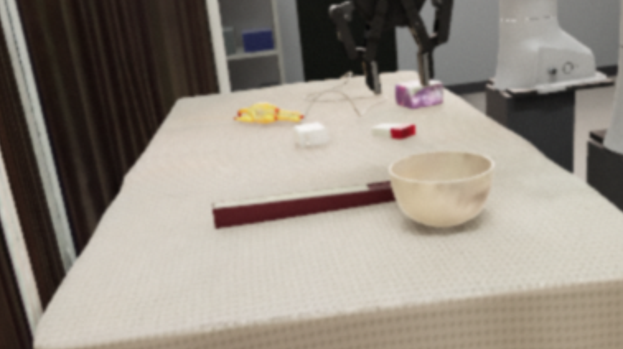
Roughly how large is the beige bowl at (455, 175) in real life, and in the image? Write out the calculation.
True size ≈ 10.5 cm
Edges: (392, 189), (490, 189)
Size in the image = 490 - 392 = 98 px
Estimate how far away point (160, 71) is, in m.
1.975
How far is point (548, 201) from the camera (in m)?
0.788
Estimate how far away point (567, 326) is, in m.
0.619
